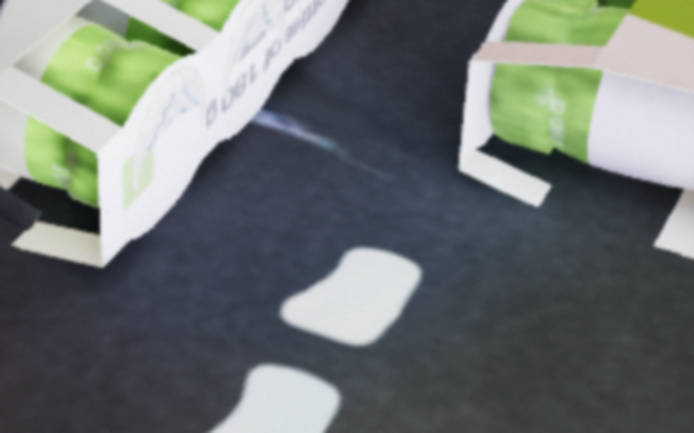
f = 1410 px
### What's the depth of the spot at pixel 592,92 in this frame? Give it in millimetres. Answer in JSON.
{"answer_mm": 475}

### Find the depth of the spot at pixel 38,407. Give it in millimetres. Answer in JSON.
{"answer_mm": 393}

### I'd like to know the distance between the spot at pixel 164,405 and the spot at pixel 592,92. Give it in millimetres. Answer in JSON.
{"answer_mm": 181}

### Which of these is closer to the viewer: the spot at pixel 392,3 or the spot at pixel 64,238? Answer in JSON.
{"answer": "spot at pixel 64,238"}

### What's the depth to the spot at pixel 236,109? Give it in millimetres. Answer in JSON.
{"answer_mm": 498}

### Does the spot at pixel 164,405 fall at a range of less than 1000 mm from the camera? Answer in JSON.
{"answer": true}

